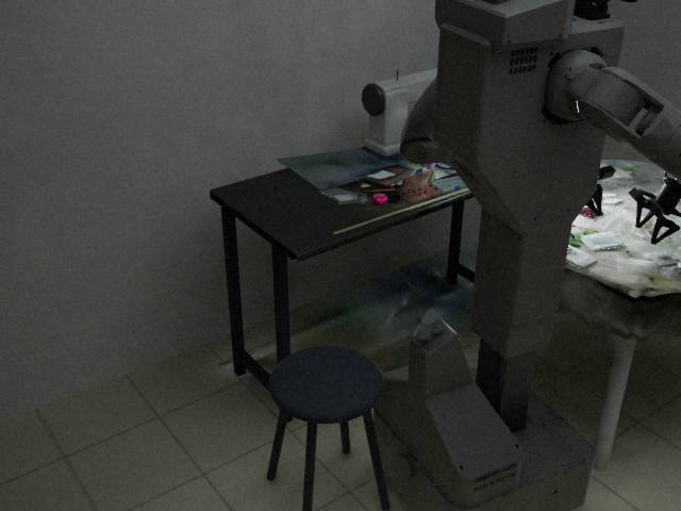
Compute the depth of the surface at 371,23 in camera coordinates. 2.99 meters
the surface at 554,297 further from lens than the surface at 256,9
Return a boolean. False
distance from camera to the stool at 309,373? 2.26 meters
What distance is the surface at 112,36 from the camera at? 2.42 meters
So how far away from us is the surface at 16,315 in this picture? 2.61 meters
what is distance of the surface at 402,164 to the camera 2.77 meters
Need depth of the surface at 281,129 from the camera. 2.94 meters
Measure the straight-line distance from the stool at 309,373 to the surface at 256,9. 1.25 meters
